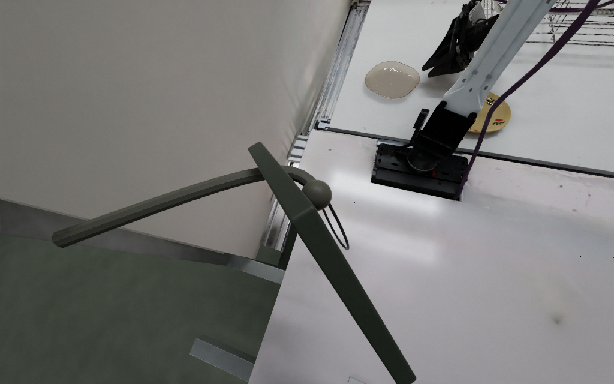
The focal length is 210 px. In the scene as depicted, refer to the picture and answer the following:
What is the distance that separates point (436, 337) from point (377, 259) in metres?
0.160

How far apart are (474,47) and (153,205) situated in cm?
73.3

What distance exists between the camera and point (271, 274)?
469 mm

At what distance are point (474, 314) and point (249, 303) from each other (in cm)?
107.7

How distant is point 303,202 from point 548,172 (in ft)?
2.158

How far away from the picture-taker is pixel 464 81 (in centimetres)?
33.4

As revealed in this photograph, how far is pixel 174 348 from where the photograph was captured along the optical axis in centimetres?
111.6

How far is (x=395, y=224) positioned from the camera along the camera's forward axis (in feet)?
1.515

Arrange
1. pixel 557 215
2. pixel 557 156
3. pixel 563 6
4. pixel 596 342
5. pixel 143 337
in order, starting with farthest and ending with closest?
1. pixel 143 337
2. pixel 563 6
3. pixel 557 156
4. pixel 557 215
5. pixel 596 342

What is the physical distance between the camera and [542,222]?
16.78 inches

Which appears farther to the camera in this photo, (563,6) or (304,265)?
(563,6)

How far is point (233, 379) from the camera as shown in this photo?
3.368ft

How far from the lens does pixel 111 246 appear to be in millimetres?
239

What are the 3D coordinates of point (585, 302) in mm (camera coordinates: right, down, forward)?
(495, 196, 366)

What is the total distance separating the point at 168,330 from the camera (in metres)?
1.155

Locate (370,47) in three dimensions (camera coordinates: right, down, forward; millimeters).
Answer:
(220, -503, 719)

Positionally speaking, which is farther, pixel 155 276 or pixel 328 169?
pixel 155 276
